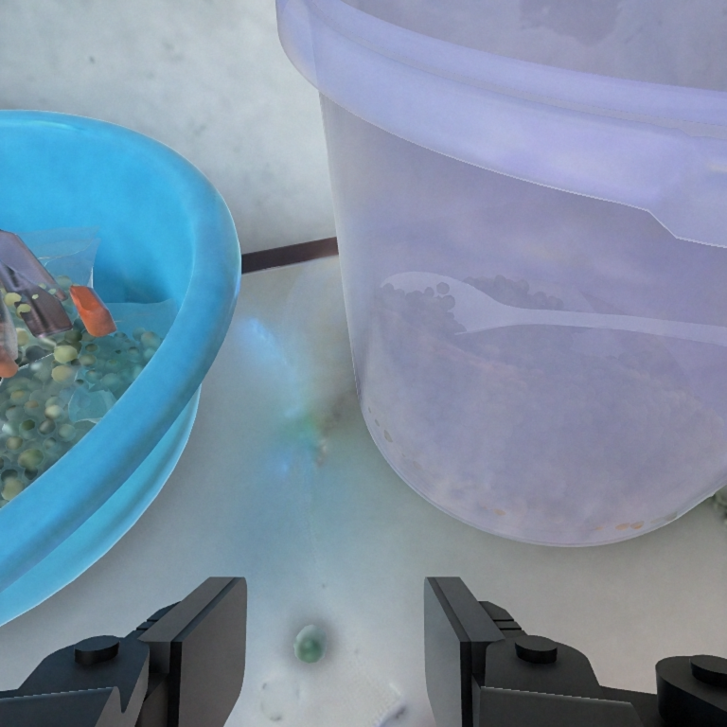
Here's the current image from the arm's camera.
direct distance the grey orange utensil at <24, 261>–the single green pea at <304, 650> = 0.194 meters
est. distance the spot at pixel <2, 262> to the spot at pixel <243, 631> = 0.196 meters
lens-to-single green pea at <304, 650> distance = 0.178 meters
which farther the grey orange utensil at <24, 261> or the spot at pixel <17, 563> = the grey orange utensil at <24, 261>
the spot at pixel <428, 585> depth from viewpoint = 0.101 meters
